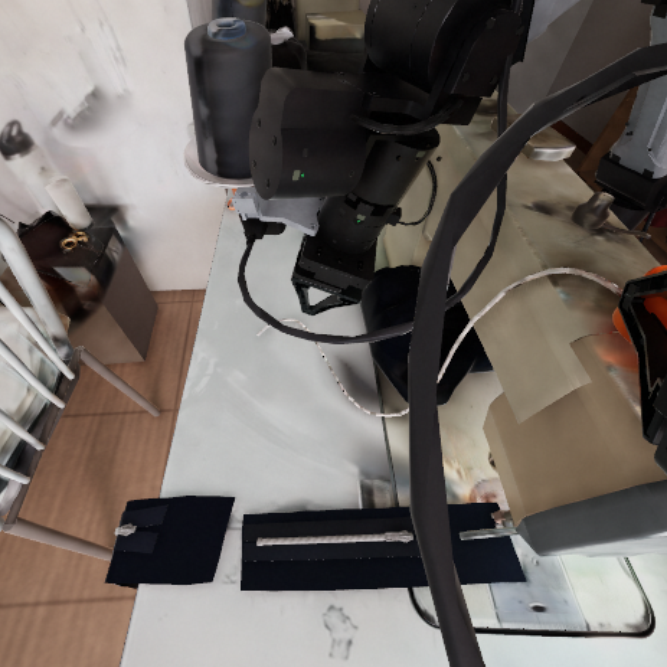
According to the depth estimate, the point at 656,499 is 0.17 m from the camera.
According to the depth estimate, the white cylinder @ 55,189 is 0.82 m from the camera.
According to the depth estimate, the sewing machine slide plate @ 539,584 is 0.34 m from the camera.
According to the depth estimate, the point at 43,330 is 0.73 m from the camera.
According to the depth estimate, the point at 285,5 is 1.06 m from the camera.
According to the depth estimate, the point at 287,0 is 1.09 m from the camera.
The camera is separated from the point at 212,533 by 0.32 m.
